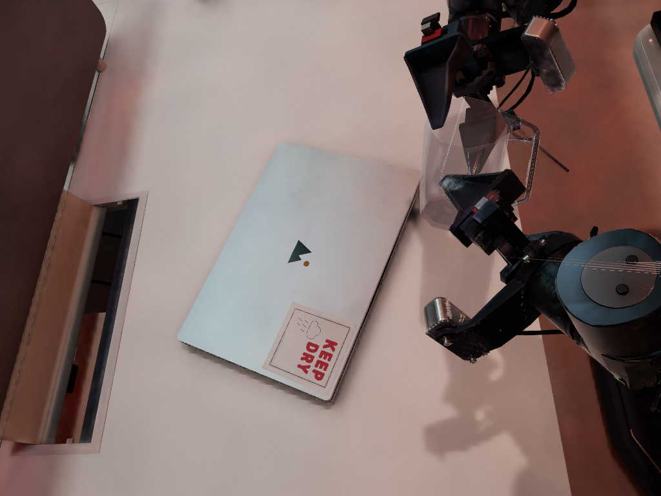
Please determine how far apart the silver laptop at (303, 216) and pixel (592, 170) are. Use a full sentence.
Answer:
As the crow flies, the silver laptop at (303, 216) to pixel (592, 170) is 109.1 cm.
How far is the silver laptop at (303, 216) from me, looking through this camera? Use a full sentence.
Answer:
The silver laptop at (303, 216) appears at a camera distance of 73.5 cm.
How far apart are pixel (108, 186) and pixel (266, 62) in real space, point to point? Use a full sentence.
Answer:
The actual distance between pixel (108, 186) and pixel (266, 62) is close to 33.6 cm.
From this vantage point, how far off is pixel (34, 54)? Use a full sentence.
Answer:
The distance between the lens and pixel (34, 54) is 85.6 cm.
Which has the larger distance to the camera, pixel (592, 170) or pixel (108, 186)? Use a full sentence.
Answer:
Between pixel (592, 170) and pixel (108, 186), the one lying at greater depth is pixel (592, 170).
